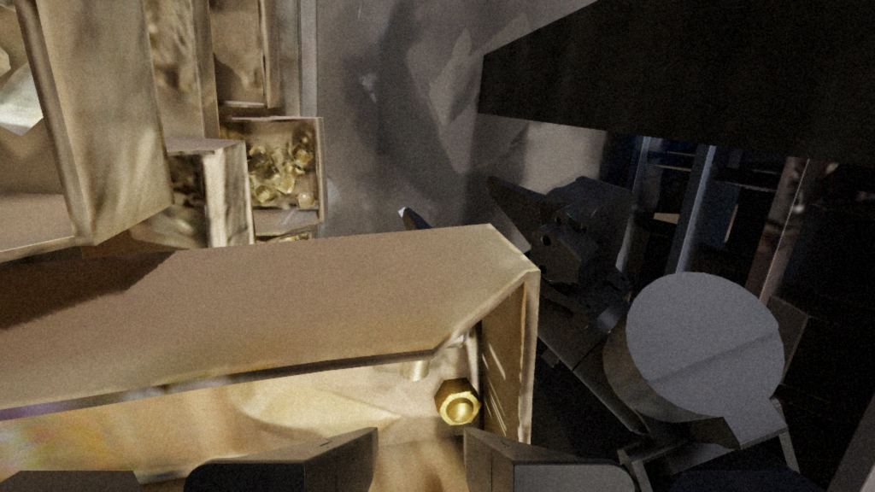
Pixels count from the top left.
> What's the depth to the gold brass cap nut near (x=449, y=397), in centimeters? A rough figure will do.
22 cm
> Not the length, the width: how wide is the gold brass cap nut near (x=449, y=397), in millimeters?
23 mm
